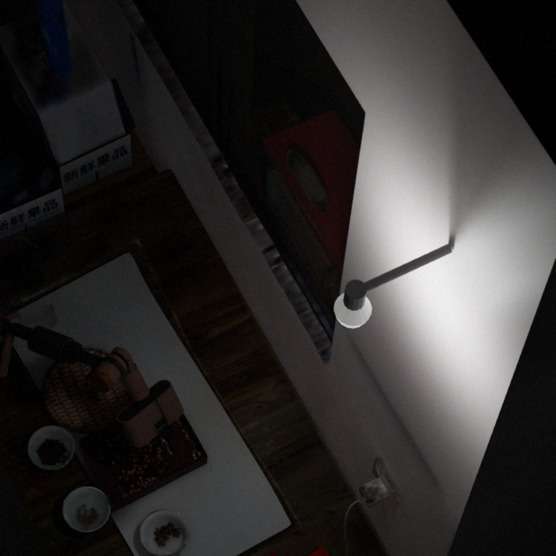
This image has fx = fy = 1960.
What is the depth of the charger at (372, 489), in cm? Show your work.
Real size ≈ 5.0 cm
Edges: (368, 482), (379, 503)
Size in the image = √((379 - 368)² + (503 - 482)²) = 24 px
Depth = focal length · real size / size in the image = 1960 · 5.0 / 24 = 408.3 cm
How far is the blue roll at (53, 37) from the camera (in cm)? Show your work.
Real size ≈ 5.9 cm
Edges: (42, 39), (67, 35)
Size in the image = √((67 - 42)² + (39 - 35)²) = 25 px
Depth = focal length · real size / size in the image = 1960 · 5.9 / 25 = 462.6 cm
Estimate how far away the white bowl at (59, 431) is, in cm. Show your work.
Real size ≈ 11.0 cm
Edges: (27, 448), (74, 448)
Size in the image = 74 - 27 = 47 px
Depth = focal length · real size / size in the image = 1960 · 11.0 / 47 = 458.7 cm
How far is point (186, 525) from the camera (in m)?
4.51
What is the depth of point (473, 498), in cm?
377.9
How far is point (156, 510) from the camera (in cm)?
452.6
